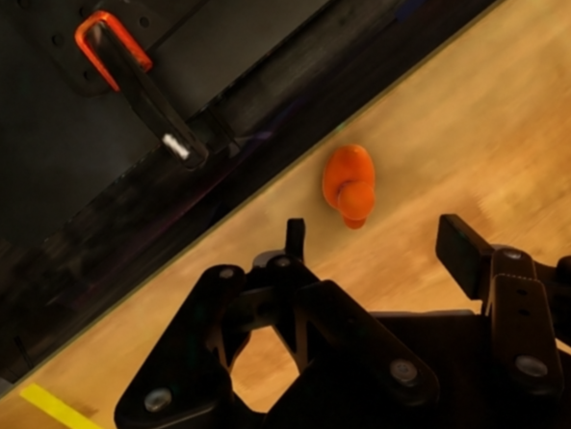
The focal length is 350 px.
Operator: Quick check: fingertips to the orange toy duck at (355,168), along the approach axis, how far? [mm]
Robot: The orange toy duck at (355,168) is 73 mm ahead.
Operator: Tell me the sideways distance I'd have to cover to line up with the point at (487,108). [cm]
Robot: That's 9.8 cm right.
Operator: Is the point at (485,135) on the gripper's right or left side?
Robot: Pretty sure it's right.
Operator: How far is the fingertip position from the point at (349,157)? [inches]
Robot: 2.8 in in a straight line.
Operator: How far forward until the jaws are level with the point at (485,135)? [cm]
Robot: 9.9 cm in the pointing direction.
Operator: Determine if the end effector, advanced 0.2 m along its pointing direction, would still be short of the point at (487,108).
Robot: No.
